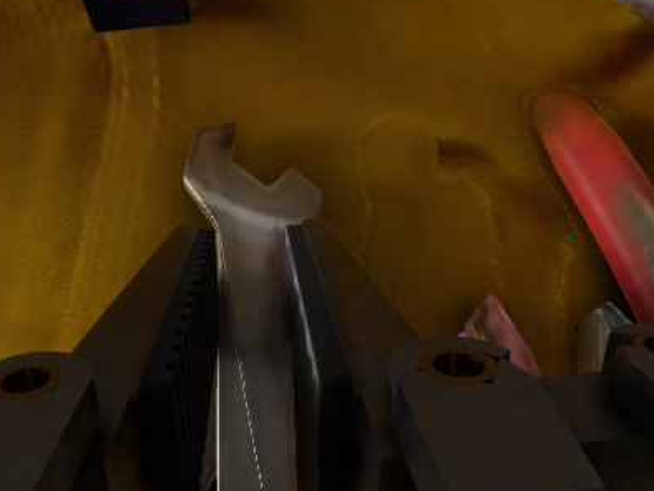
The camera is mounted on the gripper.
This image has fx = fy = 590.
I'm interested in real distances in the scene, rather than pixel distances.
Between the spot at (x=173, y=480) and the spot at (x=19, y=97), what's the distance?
13.0 cm

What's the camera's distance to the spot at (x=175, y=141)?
14.1 cm

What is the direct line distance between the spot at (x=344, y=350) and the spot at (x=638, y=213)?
9.7 cm

